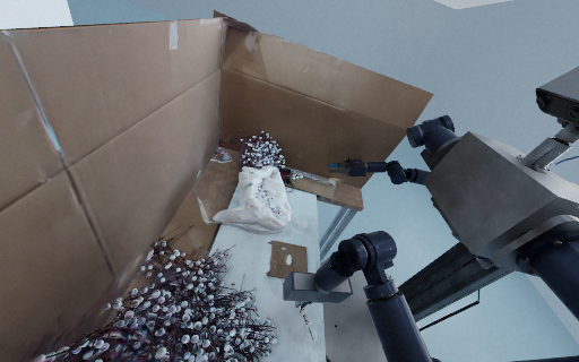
Between the spot at <502, 255> and the brown cardboard sheet near <282, 263>, the one that lies farther from the camera is the brown cardboard sheet near <282, 263>.
The camera's distance to the spot at <472, 267> comes out to 78 cm.
Between the spot at <369, 342> and the spot at <519, 230>, the more distant from the lens is the spot at <369, 342>.
Looking through the camera, the spot at <559, 114> is about 45 cm away.
In this image, the depth of the spot at <492, 195> is roughly 51 cm.
